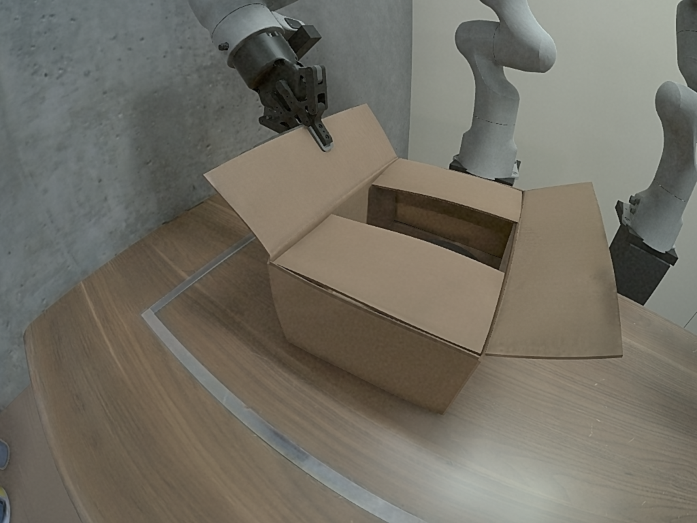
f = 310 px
what depth is the brown cardboard box at (557, 278) at
(Unit: centimeters) Tell me briefly.
Answer: 22.5 cm or so.
how much further is pixel (386, 49) than pixel (390, 333) from the cam
(Unit: centimeters) Tell me briefly.
Answer: About 73.0 cm further away.
20 cm — is pixel (378, 225) closer than that to the camera?
Answer: no
Let me know the depth of pixel (462, 469). (Unit: centimeters) Tell me briefly.
Answer: I'd say 24.0 cm.
Tell me how far it is between pixel (131, 161) and the brown cardboard box at (557, 278). (Unit: centimeters) Tell me briefly.
Answer: My estimate is 69.1 cm.
Please report the distance between the lens and pixel (452, 245). (Unit: centimeters) Tell me briefly.
Answer: Maybe 41.6 cm.
how far away is pixel (131, 161) from the camera in this shot
(Unit: centimeters) Tell me briefly.
Answer: Depth: 47.3 cm.
Compute the norm of the vector from pixel (462, 469) to pixel (386, 49). (Unit: centimeters) Tell me briefly.
Answer: approx 125.5 cm
